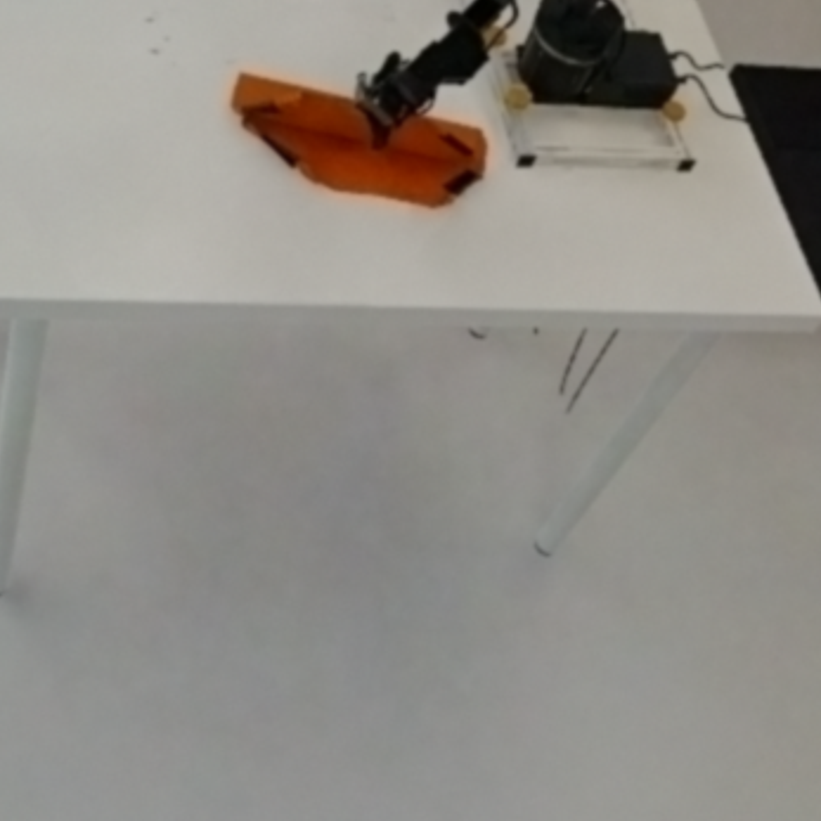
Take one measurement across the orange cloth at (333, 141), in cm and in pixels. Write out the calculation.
Real size ≈ 28.5 cm
Opposite edges: (241, 120), (482, 177)
Size in the image = √((482 − 241)² + (177 − 120)²) = 248 px
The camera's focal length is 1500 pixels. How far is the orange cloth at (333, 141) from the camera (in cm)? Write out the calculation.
Depth = focal length × real size ÷ size in the image = 1500 × 28.5 ÷ 248 = 172.4 cm
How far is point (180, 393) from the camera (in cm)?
237.5
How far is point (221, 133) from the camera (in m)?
1.68
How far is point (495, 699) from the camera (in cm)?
225.2
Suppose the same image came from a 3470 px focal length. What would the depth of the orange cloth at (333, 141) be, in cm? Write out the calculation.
Depth = focal length × real size ÷ size in the image = 3470 × 28.5 ÷ 248 = 398.8 cm
